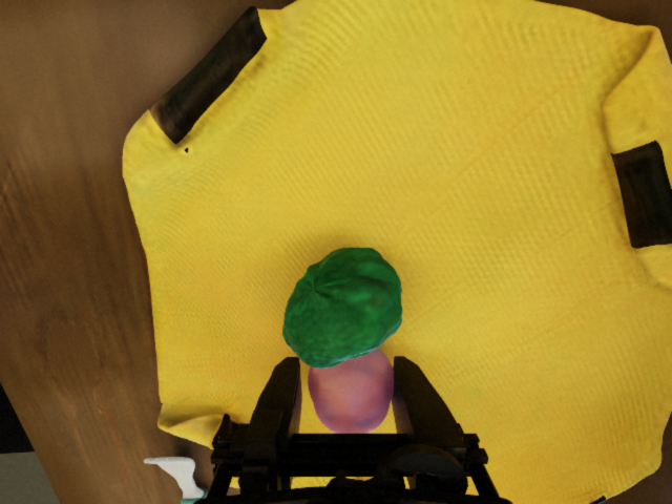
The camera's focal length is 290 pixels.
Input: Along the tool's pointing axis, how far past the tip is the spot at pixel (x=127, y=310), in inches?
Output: 0.5 in
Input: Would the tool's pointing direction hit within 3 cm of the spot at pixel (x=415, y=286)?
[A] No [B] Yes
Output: [A] No
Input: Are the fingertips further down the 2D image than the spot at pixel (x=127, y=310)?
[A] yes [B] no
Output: [A] yes
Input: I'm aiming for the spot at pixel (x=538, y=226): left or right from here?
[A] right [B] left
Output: [A] right
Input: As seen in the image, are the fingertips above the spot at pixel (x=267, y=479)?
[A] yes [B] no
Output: [A] yes
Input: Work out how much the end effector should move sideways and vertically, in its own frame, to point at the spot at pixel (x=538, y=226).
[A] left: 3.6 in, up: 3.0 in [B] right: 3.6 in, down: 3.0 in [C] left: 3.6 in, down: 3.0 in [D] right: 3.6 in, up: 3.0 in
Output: [D] right: 3.6 in, up: 3.0 in
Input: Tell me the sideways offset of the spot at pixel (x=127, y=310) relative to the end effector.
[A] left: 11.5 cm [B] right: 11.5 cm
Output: [A] left: 11.5 cm
